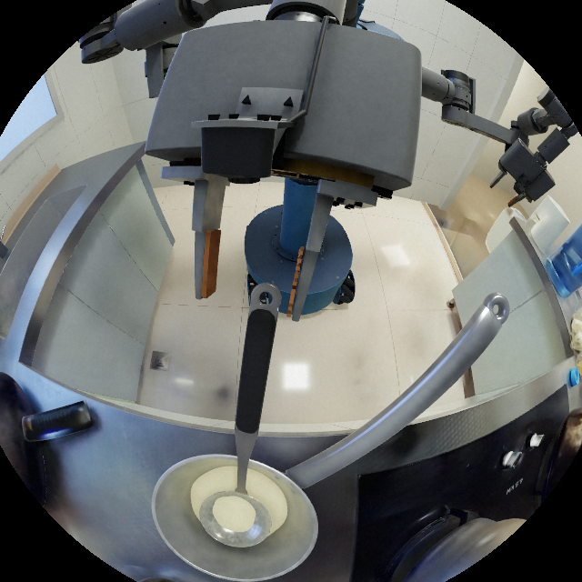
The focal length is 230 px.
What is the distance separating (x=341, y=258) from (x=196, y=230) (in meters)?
0.97

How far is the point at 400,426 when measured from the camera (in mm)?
138

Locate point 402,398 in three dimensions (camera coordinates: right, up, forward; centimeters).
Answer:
(8.3, -8.0, 14.2)

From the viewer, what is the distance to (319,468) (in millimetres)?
160

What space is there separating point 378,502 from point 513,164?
2.298ft

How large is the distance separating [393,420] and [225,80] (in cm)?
23.4

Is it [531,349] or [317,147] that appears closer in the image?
[317,147]

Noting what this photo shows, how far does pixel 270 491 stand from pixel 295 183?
30.95 inches

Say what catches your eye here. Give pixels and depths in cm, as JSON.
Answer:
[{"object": "ladle", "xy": [252, 394], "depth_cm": 15.6}, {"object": "silver pan", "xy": [183, 476], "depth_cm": 17.5}, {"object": "white container", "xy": [536, 230], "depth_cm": 50.8}, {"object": "cabinet door", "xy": [127, 205], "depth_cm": 71.9}]

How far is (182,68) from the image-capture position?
0.218ft

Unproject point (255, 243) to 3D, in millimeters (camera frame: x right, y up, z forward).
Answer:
(-168, 224, 1038)

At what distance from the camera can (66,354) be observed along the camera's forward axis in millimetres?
425

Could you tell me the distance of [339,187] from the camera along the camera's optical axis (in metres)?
0.09

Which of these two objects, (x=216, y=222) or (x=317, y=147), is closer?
(x=317, y=147)

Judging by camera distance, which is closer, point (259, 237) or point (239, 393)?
point (239, 393)

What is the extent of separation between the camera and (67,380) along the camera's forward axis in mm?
409

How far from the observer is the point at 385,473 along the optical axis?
21.9cm

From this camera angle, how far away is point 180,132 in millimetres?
80
